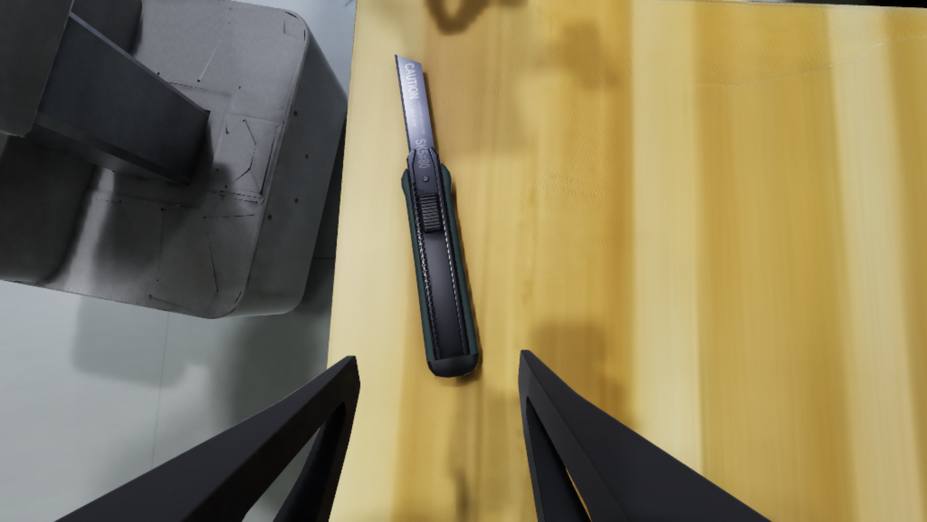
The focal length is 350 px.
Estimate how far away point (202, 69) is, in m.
0.55
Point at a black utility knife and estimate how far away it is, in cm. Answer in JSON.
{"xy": [458, 340], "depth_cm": 23.2}
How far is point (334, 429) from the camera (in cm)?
10.4
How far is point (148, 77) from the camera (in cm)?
44.4
